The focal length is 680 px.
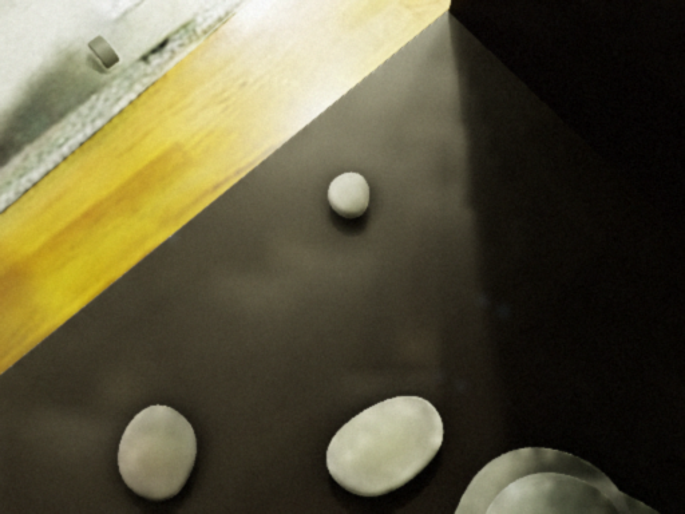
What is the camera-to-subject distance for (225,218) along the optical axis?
1.087 feet

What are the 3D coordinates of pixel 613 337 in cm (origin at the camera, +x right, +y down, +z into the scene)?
(12.7, 3.8, 31.8)

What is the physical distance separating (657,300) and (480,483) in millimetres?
125

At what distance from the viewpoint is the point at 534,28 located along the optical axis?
12.14 inches

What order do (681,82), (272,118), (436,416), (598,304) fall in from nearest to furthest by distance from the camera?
(681,82) < (436,416) < (598,304) < (272,118)

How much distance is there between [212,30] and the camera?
1.17 m

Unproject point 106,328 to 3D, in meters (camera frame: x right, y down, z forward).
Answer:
(-0.111, 0.034, 0.319)

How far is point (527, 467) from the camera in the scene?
0.922 ft

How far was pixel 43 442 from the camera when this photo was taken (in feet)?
1.01

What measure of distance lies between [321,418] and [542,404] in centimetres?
10.2

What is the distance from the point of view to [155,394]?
312 millimetres

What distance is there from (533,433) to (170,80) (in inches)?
39.72

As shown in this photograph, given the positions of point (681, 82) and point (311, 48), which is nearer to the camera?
point (681, 82)

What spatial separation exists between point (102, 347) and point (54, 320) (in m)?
0.82

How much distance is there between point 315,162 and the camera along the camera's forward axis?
33.8 cm

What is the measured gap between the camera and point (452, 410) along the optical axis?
31.0 cm

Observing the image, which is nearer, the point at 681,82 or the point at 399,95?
the point at 681,82
